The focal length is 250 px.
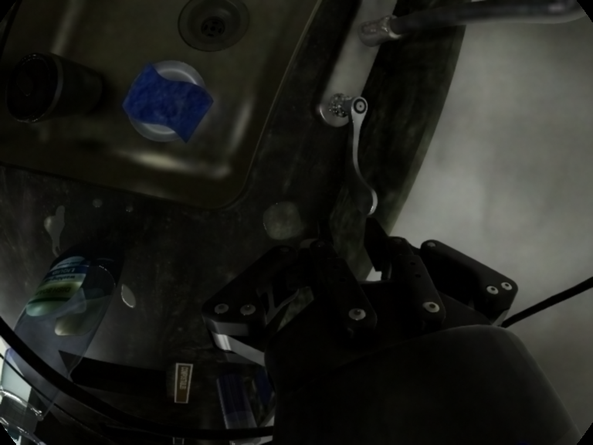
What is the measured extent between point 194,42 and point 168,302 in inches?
15.78

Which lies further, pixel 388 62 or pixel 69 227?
pixel 388 62

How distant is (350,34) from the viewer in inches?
8.52

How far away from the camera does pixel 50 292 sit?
0.137 meters

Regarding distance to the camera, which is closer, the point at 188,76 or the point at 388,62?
the point at 388,62

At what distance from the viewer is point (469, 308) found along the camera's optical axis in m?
0.073

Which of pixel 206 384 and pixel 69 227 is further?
pixel 206 384

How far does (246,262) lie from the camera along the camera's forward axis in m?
0.326

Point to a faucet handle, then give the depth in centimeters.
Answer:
(367, 198), 22.0 centimeters

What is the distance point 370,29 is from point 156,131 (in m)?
0.315

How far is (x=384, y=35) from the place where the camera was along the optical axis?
0.632 feet

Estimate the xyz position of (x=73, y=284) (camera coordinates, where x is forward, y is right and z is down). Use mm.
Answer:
(154, -203, 57)

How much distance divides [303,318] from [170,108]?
313mm

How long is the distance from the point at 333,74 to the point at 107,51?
0.357 metres

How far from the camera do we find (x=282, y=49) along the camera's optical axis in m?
0.302

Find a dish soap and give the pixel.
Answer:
(82,274)

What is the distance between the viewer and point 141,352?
1.081ft

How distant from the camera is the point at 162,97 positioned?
0.853 ft

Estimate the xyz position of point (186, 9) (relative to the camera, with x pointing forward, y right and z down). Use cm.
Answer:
(26.2, -17.6, -34.0)

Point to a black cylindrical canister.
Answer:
(80,80)
